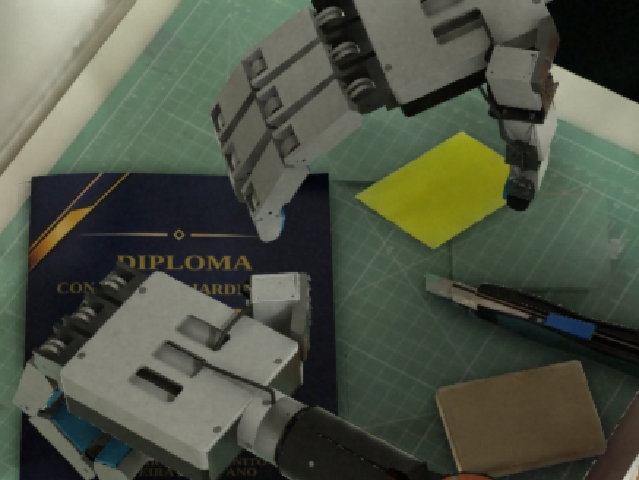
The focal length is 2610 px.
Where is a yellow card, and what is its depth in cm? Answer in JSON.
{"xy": [417, 201], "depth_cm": 191.1}
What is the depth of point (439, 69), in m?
1.696
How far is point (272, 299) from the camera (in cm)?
161.5
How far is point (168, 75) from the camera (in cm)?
198.2
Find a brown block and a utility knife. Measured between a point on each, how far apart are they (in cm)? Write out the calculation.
Brown block: at (483, 410), depth ≈ 180.8 cm
Utility knife: at (551, 322), depth ≈ 183.6 cm
Difference across the image ≈ 8.0 cm
Depth difference = 183.6 − 180.8 = 2.8 cm
Distance = √(difference across the image² + depth difference²) = √(8.0² + 2.8²) = 8.5 cm
